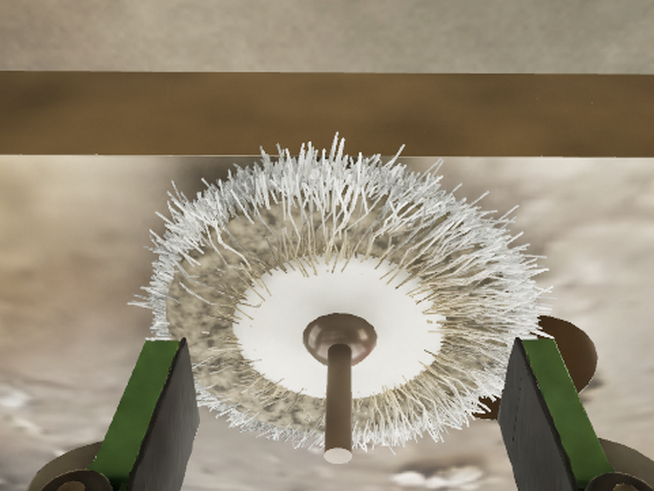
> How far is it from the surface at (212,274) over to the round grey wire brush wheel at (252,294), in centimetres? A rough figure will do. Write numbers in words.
one centimetre
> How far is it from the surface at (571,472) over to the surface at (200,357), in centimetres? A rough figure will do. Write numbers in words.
ten centimetres
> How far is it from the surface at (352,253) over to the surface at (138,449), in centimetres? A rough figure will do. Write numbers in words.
six centimetres
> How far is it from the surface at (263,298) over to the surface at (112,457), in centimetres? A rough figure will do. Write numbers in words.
five centimetres
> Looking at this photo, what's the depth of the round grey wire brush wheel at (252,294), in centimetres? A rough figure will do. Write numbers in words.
sixteen centimetres
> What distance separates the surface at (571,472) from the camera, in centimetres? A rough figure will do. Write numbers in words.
eleven centimetres
